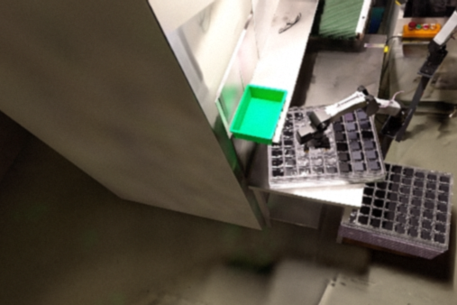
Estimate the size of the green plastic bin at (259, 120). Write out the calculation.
Actual size ≈ 23.9 cm
Opposite edges: (249, 140), (266, 87)
Apparent size = √((266 − 249)² + (140 − 87)²) = 56 px
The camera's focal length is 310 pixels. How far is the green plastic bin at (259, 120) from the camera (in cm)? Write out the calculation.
Distance from the camera = focal length × actual size ÷ apparent size = 310 × 23.9 ÷ 56 = 132.3 cm
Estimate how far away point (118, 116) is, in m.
1.32
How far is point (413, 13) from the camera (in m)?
1.95
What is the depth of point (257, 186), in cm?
164.0
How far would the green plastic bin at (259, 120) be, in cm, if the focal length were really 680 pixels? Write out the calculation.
Distance from the camera = focal length × actual size ÷ apparent size = 680 × 23.9 ÷ 56 = 290.2 cm
